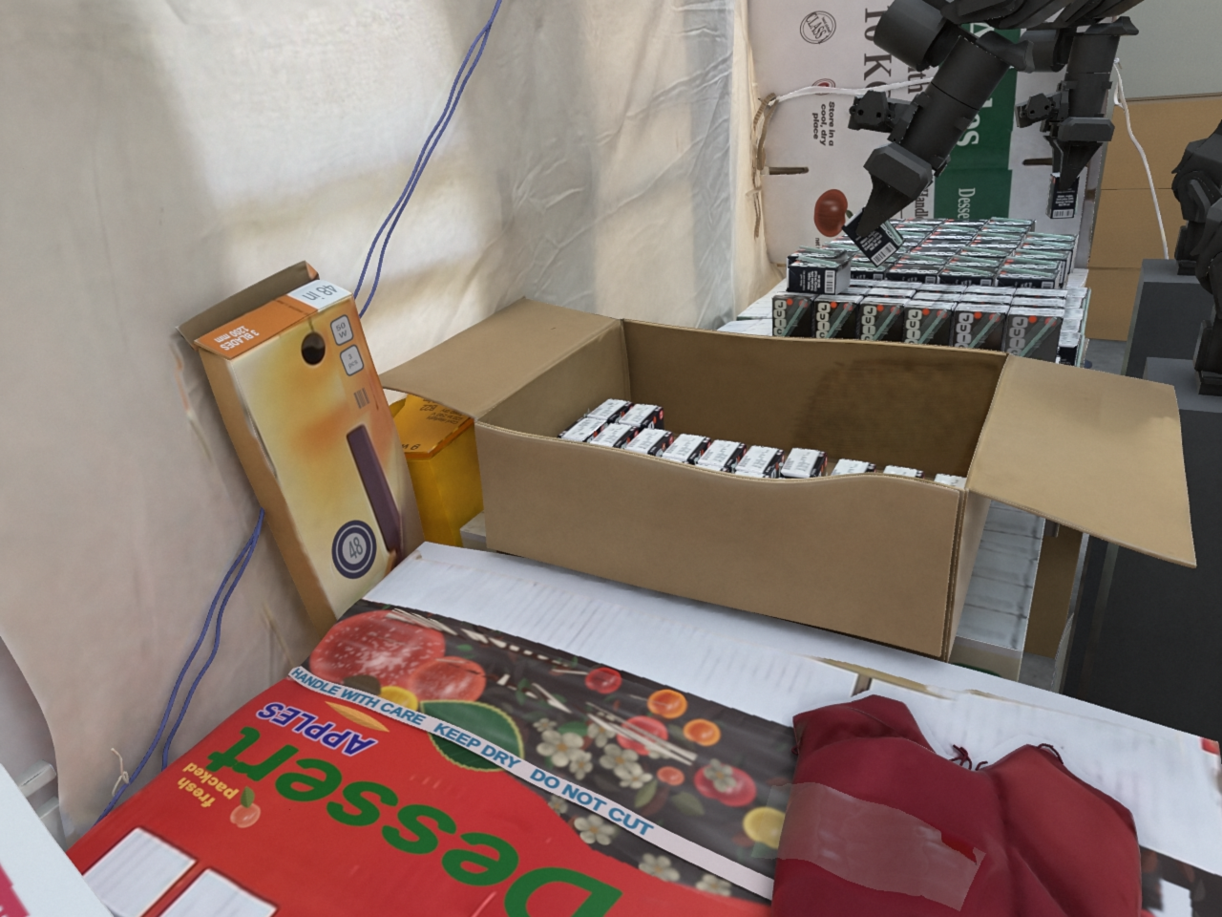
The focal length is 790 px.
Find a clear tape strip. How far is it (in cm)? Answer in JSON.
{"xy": [817, 831], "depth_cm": 42.0}
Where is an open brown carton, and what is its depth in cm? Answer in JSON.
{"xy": [896, 549], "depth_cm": 51.9}
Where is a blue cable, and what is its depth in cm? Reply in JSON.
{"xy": [233, 585], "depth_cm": 61.9}
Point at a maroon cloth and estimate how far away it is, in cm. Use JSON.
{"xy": [1039, 814], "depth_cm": 42.5}
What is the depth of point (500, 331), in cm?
82.8
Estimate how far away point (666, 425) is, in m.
0.907
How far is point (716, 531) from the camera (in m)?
0.580
